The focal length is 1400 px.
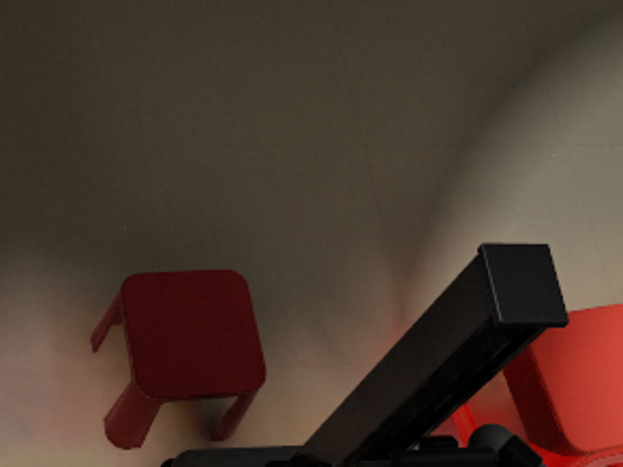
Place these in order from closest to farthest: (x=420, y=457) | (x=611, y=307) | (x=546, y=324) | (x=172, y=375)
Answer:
(x=546, y=324)
(x=420, y=457)
(x=172, y=375)
(x=611, y=307)

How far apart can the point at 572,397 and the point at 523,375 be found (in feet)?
0.360

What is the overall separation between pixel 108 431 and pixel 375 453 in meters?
0.745

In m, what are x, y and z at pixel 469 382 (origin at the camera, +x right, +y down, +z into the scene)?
(0.246, 0.231, 2.190)

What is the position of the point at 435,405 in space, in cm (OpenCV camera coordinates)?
(19.7, 27.4, 223.2)

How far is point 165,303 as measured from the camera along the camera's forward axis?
2868 mm

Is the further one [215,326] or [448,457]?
[215,326]

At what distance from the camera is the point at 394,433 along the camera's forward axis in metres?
2.370

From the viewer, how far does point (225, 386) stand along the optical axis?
282.3 cm

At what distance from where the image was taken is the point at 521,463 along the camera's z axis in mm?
2269

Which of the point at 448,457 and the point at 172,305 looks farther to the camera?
the point at 172,305

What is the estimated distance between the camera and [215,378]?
9.265ft

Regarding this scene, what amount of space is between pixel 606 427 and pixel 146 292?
96.9 centimetres

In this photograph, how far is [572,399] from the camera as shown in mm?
2845

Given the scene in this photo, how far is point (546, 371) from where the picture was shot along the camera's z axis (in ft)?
9.374

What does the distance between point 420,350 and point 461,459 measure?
186mm

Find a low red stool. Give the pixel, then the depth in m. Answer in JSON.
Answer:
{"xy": [204, 335], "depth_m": 2.862}

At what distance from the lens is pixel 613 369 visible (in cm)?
291.4
